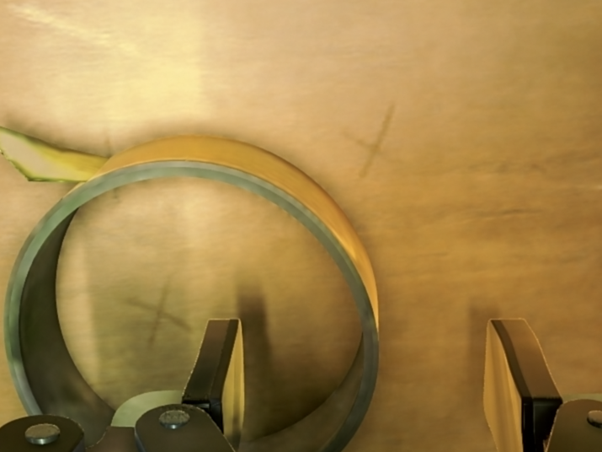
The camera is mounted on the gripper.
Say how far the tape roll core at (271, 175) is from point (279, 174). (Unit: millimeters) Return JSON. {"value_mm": 4}
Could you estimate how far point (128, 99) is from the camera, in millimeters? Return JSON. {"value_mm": 210}
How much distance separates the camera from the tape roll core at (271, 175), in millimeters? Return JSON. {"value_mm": 196}
